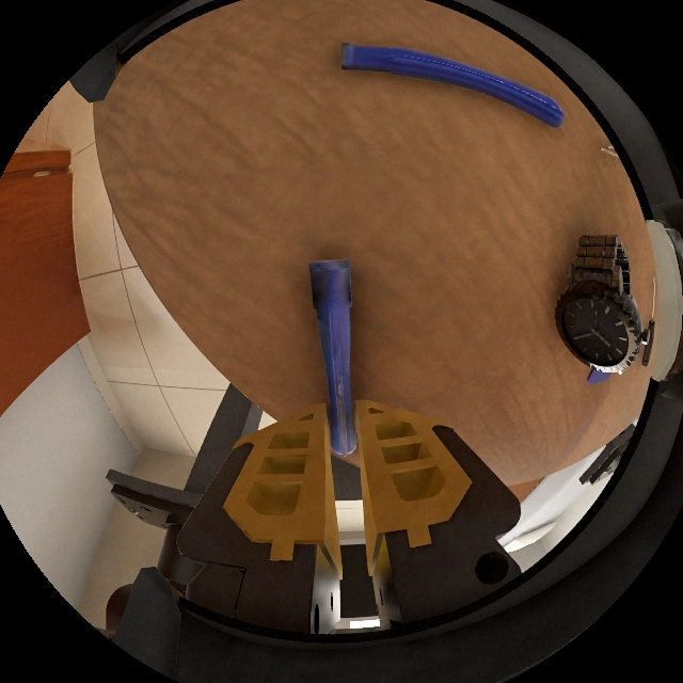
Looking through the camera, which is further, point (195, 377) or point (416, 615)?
point (195, 377)

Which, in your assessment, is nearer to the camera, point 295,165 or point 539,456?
point 295,165

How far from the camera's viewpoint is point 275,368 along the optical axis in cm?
9.6

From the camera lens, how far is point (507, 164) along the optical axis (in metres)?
0.060

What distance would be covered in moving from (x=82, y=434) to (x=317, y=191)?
5.371 ft

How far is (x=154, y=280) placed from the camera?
0.076m

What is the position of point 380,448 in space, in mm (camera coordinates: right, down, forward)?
(9, 26, 59)

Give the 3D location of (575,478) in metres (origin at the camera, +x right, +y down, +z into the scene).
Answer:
(1.388, 0.813, 0.941)

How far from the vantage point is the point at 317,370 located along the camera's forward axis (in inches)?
3.82

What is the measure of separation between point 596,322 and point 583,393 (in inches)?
3.54

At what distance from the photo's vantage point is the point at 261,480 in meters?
0.049

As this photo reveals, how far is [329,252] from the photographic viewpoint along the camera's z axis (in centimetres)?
7.6

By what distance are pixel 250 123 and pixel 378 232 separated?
5.3 centimetres

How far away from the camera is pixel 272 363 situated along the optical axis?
95 millimetres

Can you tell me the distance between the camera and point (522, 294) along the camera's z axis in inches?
3.27

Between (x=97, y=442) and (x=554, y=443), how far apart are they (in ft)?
5.835
